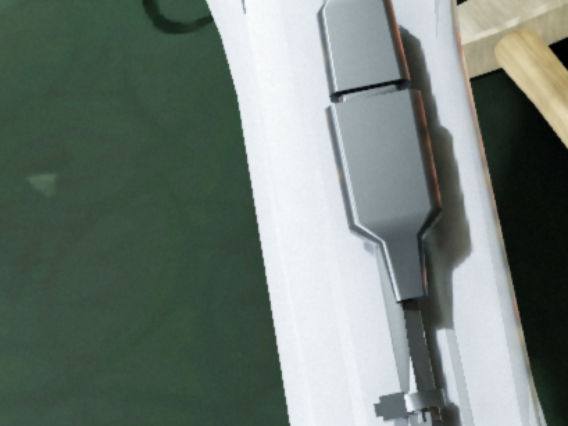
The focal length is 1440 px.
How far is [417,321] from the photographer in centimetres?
26.0

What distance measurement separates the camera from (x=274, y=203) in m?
0.28

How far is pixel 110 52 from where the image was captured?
0.65 m

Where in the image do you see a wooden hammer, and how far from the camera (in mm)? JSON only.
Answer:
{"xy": [518, 47], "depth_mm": 578}

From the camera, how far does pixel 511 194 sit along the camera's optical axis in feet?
1.82

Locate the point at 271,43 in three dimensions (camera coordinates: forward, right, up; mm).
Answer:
(284, -2, 33)

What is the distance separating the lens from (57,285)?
0.57 meters

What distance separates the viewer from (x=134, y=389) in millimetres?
528

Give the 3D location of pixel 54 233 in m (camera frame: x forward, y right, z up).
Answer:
(0.585, -0.090, -0.008)

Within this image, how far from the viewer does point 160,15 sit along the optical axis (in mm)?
662

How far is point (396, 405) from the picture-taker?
0.838 feet
